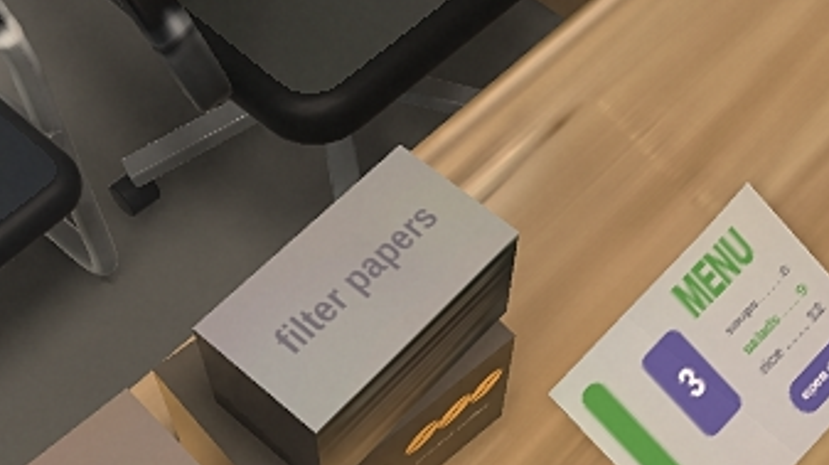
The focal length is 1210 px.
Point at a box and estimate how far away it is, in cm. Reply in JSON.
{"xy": [330, 372], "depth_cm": 51.0}
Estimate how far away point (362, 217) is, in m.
0.550
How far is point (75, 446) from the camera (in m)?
0.509
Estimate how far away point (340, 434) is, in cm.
52.2
